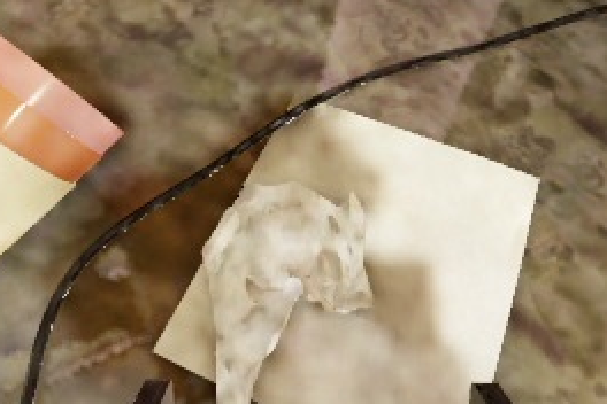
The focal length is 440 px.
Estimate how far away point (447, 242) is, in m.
0.22
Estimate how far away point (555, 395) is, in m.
0.20
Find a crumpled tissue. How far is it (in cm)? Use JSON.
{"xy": [267, 242], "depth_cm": 19.3}
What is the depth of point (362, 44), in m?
0.28
